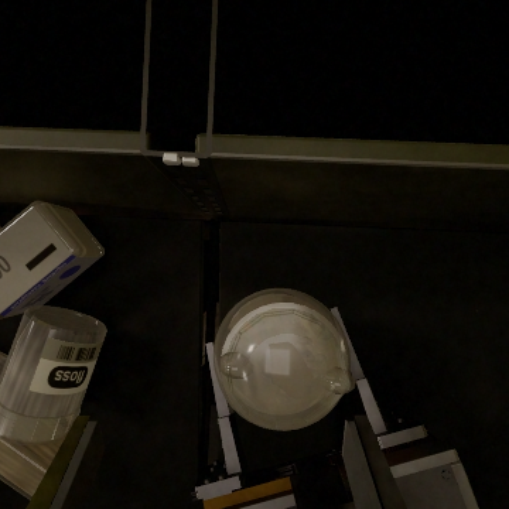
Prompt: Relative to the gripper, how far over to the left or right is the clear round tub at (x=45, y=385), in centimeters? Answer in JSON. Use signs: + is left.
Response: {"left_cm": 12.9}

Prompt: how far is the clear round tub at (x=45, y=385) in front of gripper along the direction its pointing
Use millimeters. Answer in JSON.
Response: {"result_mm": 107}

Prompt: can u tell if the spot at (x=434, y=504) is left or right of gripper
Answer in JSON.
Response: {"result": "right"}

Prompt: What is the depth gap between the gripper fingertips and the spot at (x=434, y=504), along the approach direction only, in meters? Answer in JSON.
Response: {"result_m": 0.030}

